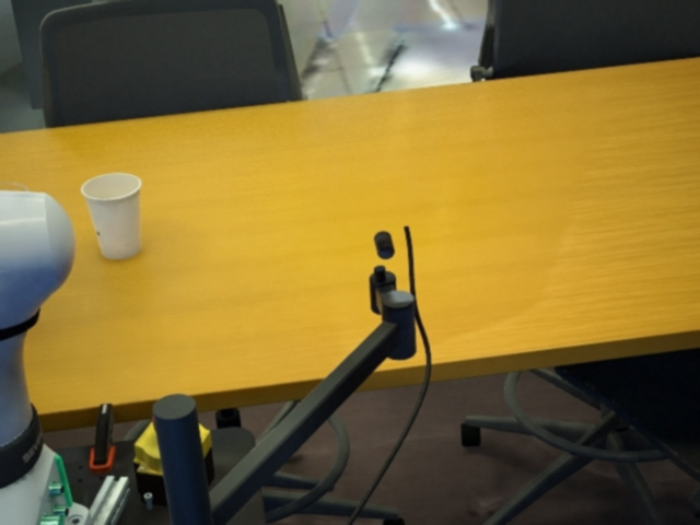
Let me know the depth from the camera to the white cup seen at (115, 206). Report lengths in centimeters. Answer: 190 cm.
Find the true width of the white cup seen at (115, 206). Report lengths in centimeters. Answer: 7 cm.
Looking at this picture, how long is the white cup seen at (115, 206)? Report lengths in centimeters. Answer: 13 cm.
